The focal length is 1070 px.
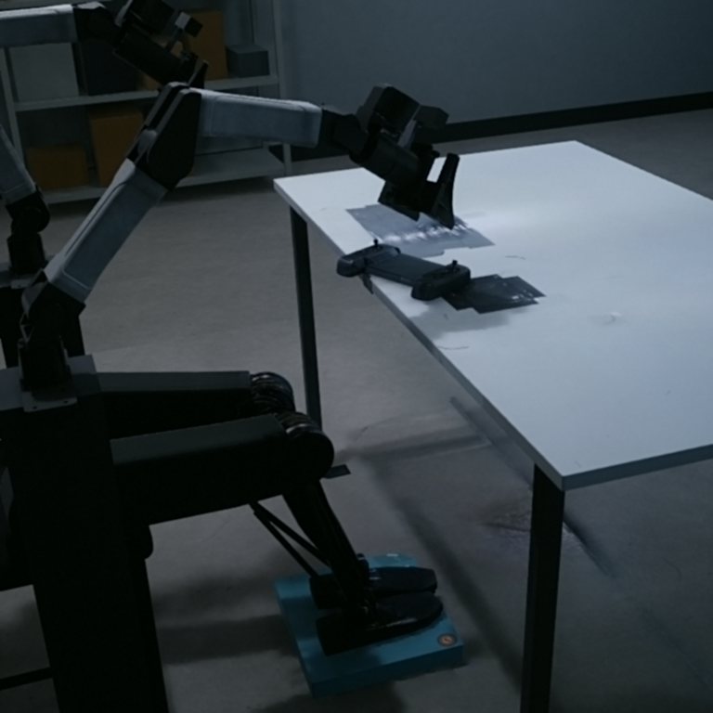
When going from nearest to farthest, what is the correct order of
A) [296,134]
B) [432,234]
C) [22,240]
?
[296,134] → [22,240] → [432,234]

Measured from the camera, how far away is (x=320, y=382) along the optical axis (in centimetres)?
318.6

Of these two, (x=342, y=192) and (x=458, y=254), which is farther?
(x=342, y=192)

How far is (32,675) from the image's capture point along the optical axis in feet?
5.747

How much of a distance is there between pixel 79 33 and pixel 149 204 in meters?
0.508

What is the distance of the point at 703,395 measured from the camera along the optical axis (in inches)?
53.92

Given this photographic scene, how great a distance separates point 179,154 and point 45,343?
1.025ft

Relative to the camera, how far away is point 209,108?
1426mm

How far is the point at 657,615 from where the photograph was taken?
2142 millimetres

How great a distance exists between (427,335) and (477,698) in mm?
764

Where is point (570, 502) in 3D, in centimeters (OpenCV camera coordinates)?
(50.7, 34.7, 253.2)

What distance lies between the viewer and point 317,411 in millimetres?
2626

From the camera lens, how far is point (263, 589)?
2284 millimetres

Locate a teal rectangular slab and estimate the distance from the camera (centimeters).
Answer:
(343, 672), 197.7 centimeters

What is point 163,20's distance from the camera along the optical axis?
1829 millimetres

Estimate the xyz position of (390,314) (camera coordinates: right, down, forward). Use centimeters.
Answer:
(11.6, -14.4, 364.8)

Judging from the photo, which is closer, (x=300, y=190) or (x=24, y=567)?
(x=24, y=567)

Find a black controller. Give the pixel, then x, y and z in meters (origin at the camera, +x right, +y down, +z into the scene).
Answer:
[422,285], at (0.106, -0.113, 1.705)

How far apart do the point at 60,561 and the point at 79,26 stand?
0.878m
